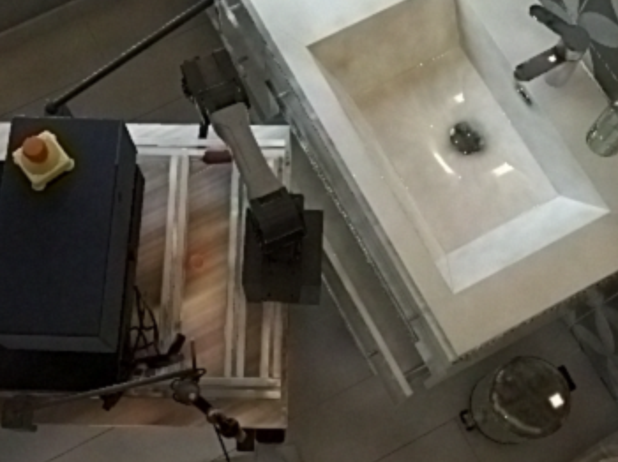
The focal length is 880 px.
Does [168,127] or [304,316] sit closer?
[168,127]

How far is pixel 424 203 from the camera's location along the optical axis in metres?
1.729

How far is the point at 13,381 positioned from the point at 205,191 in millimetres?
514

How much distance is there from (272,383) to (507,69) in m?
0.747

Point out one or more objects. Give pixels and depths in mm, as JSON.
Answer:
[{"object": "metal trash bin", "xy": [528, 408], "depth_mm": 2086}]

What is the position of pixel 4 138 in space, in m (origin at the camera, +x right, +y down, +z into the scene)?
(-0.633, -0.193, 1.806)

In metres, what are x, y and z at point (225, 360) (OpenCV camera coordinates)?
(-0.156, 0.238, 1.640)

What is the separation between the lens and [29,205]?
150.6 centimetres

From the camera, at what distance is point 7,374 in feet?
5.177

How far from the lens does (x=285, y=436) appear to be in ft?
7.441

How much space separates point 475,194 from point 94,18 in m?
1.496

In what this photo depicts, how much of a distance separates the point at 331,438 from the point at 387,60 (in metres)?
1.054

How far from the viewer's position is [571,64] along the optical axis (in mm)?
1576

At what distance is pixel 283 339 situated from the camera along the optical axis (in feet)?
5.553

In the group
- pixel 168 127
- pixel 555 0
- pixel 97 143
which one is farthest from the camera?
pixel 168 127

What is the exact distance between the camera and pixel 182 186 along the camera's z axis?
1739mm

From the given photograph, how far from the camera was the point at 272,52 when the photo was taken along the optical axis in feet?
5.762
